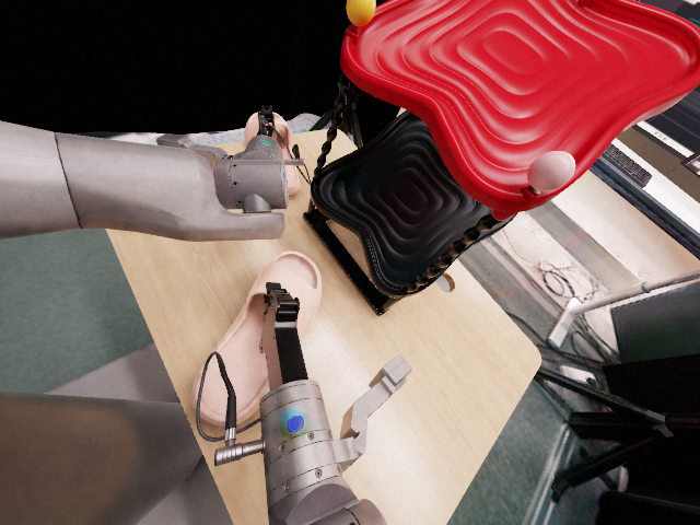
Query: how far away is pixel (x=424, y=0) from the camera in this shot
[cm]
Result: 28.8 centimeters.
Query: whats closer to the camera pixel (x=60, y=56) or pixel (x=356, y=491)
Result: Pixel (x=356, y=491).
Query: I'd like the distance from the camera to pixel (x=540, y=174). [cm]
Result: 19.2 centimeters.
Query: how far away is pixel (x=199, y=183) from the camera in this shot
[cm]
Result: 23.4 centimeters.
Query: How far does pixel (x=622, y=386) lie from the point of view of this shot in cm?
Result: 131.8 centimeters.
